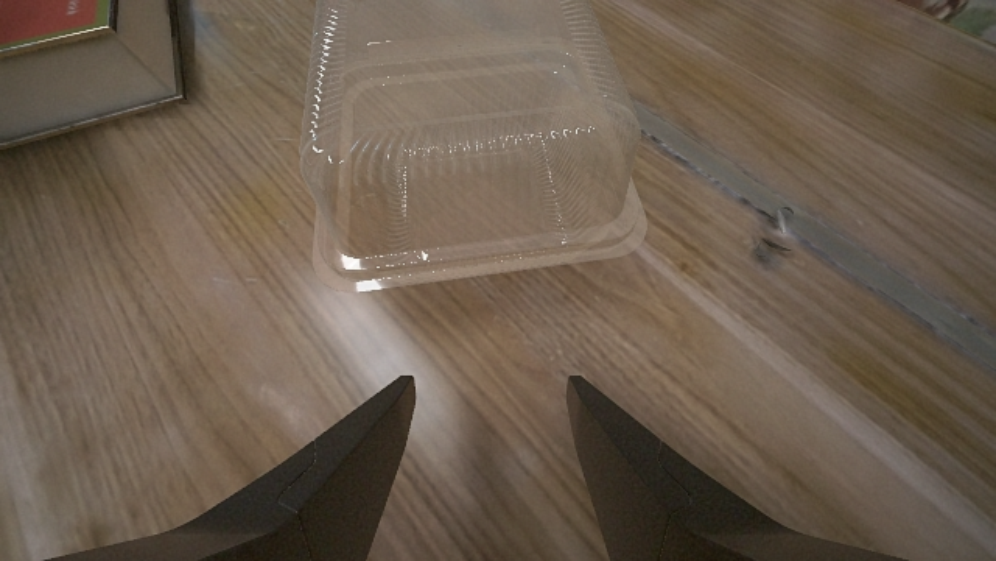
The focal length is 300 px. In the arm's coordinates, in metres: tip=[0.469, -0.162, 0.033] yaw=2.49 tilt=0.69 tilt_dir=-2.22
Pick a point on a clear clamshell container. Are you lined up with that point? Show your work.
Clear clamshell container: pixel (388, 127)
Spot straight below the gripper: (492, 391)
Gap right in the picture ≈ -0.029 m
Gap up in the picture ≈ 0.069 m
Picture right, in the arm's axes = (cos(yaw), sin(yaw)) = (cos(2.49), sin(2.49)) = (-0.795, 0.606)
Picture up, in the arm's axes = (-sin(yaw), cos(yaw)) = (-0.606, -0.795)
Move = gap right × picture right + gap up × picture up = -0.029 × (-0.795, 0.606) + 0.069 × (-0.606, -0.795) = (-0.019, -0.072) m
New position = tip + move = (0.469, -0.162) + (-0.019, -0.072) = (0.450, -0.234) m
Distance to move = √((-0.019)² + (-0.072)²) = 0.074 m
Lined up (within 0.02 m)? 0.074 ≥ 0.02, so no
